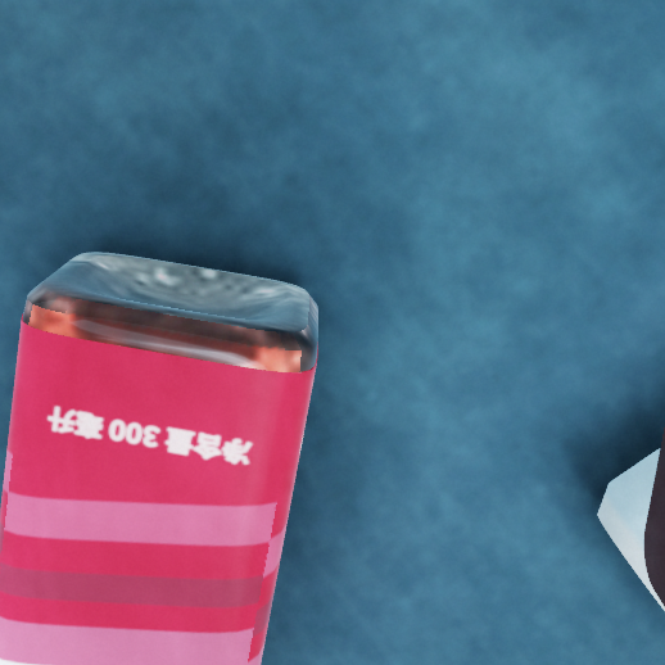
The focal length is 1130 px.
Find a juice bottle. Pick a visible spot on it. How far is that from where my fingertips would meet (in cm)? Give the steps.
Where the fingertips would meet: at (253, 454), depth ~ 12.5 cm
Juice bottle: at (164, 429), depth ~ 20.7 cm
Forward = object depth - fingertip depth = 20.7 - 12.5 = 8.2 cm
Right of the fingertips ~ -1.1 cm
Down from the fingertips ~ 0.1 cm
Total distance = sqrt(forward**2 + right**2 + down**2) = sqrt(8.2**2 + (-1.1)**2 + 0.1**2) = 8.3 cm
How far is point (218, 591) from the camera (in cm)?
21.4
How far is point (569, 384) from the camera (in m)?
0.254
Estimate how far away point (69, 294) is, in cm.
20.7
